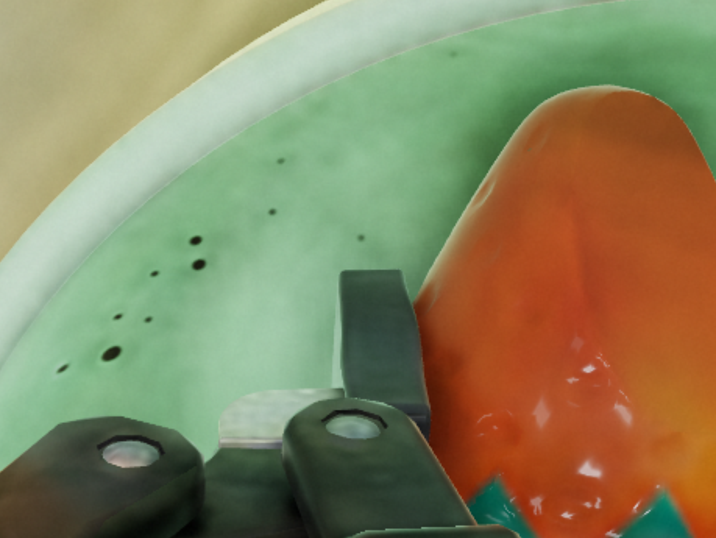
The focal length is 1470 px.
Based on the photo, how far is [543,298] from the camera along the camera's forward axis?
0.143 meters

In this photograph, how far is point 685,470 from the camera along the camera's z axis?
0.454ft

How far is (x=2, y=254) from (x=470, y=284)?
6.8cm

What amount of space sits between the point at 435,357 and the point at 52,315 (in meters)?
0.043

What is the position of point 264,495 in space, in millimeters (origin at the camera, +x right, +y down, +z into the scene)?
(-8, 19, 123)

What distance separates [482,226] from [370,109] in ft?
0.097

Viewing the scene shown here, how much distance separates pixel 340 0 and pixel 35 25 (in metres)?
0.055

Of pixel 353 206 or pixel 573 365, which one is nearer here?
pixel 573 365

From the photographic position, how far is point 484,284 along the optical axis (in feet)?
0.481

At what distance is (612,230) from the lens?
14.7 cm

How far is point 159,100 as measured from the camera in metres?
0.179

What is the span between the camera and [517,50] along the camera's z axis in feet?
0.561

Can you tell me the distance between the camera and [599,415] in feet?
0.453

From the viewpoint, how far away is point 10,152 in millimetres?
181

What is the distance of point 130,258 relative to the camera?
0.558 ft

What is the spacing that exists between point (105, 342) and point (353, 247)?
0.033m

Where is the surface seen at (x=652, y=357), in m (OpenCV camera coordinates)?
(0.028, 0.008, 0.142)

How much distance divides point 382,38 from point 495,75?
0.187ft

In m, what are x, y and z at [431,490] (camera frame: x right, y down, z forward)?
(0.006, 0.017, 0.113)
